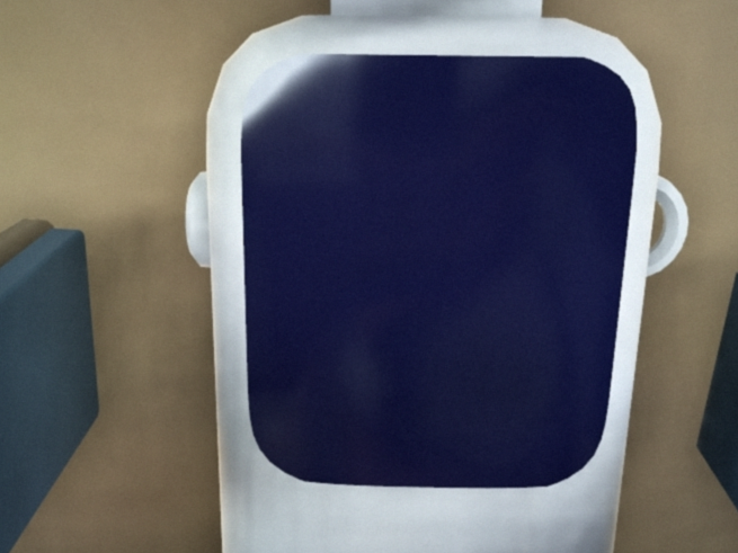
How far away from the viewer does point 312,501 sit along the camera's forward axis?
0.221ft

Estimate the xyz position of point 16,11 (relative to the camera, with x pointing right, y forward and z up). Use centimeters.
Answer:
(-4.2, 9.4, 3.2)

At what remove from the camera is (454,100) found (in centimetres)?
5.7

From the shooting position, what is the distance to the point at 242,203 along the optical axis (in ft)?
0.201

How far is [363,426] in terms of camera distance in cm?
6.4

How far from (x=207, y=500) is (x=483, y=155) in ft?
0.217

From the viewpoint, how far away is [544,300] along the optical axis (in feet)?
0.202

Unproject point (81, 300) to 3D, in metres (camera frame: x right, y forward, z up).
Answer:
(-0.029, 0.079, -0.002)

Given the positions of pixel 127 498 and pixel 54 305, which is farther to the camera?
pixel 127 498

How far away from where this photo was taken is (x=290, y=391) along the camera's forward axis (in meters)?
0.064

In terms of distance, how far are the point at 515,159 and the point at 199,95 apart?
5.0 centimetres

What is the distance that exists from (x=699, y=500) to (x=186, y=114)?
0.266ft

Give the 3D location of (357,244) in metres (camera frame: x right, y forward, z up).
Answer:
(-0.001, 0.060, 0.002)

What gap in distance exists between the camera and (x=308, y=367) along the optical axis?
0.063 m

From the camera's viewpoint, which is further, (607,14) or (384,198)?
(607,14)

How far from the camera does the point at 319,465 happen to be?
0.216ft

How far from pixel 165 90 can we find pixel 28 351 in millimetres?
40

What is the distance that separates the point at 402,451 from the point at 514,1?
3.7cm

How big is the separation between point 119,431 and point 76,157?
3.5 cm

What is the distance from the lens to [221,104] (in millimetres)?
62
